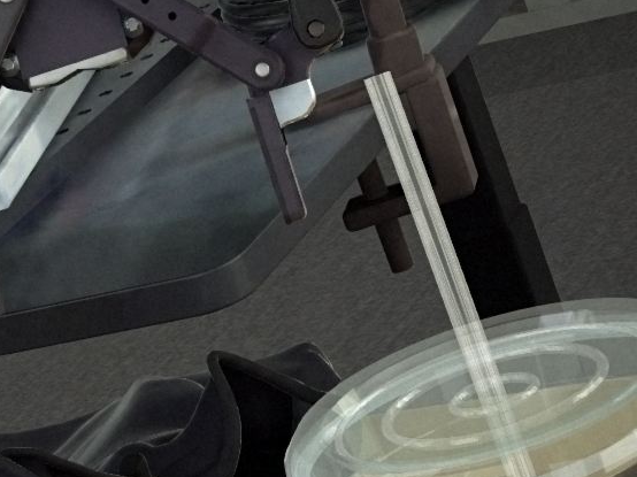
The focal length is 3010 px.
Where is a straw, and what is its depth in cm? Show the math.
Pixel: (457, 295)
Opposite edges: (376, 75), (493, 397)
Size in the image = √((493 - 376)² + (397 - 75)²) = 343 px
Real size ≈ 7.3 cm
Distance = focal length · real size / size in the image = 3010 · 7.3 / 343 = 64.1 cm
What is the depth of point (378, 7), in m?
1.251
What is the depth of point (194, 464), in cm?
89.1
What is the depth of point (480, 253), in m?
2.066
